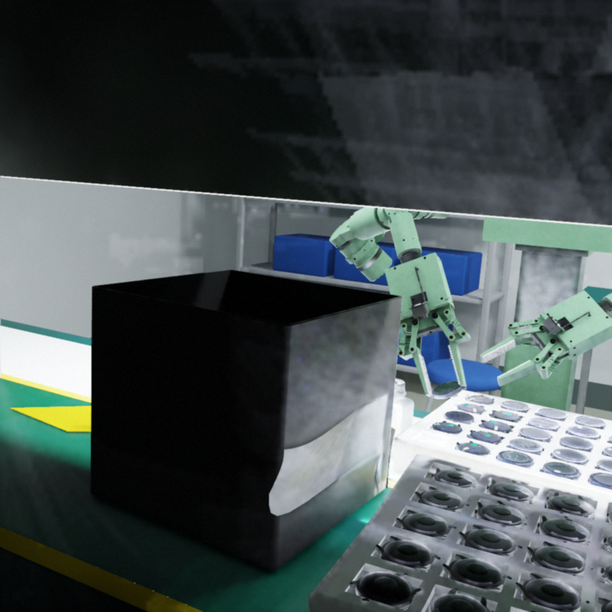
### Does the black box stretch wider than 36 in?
No

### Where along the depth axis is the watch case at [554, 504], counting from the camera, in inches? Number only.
30.9

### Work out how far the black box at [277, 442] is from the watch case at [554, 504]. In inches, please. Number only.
12.5

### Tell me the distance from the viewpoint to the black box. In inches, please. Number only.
30.8

